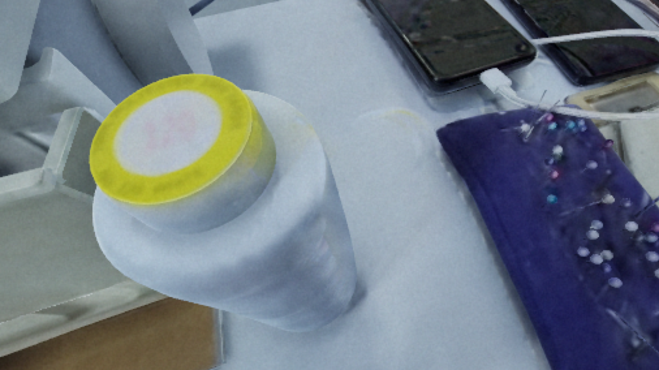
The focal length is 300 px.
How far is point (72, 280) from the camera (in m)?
0.09
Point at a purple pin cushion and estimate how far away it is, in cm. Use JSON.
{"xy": [581, 209], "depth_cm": 12.7}
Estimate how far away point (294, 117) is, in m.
0.06
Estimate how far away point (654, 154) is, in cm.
18.3
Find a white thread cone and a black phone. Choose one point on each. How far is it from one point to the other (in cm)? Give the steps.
White thread cone: at (203, 188), depth ≈ 4.3 cm
Black phone: at (461, 35), depth ≈ 20.5 cm
Offset in the image plane ≈ 13.6 cm
Depth offset = 20.5 - 4.3 = 16.2 cm
Straight-line distance = √(offset in the image plane² + depth offset²) = √(13.6² + 16.2²) = 21.2 cm
